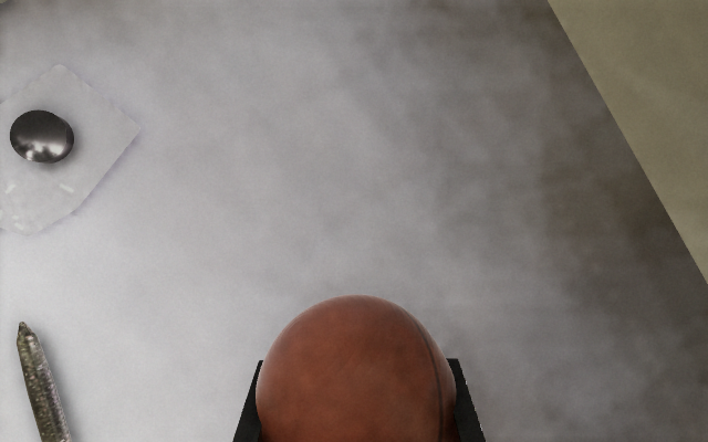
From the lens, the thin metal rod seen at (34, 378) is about 15.9 cm away.
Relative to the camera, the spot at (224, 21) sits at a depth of 18.4 cm.
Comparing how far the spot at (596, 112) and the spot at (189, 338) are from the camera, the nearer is the spot at (189, 338).
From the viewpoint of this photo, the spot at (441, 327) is 19.4 cm away.
